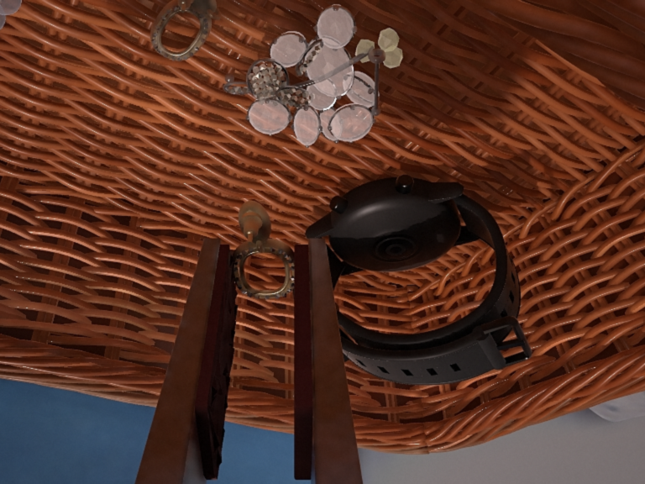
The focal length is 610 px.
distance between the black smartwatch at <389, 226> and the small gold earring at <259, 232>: 3.2 inches
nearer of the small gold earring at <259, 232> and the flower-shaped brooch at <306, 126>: the small gold earring
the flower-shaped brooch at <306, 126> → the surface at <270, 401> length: 4.4 inches
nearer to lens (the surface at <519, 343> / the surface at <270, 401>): the surface at <519, 343>
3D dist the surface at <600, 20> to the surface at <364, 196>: 4.2 inches
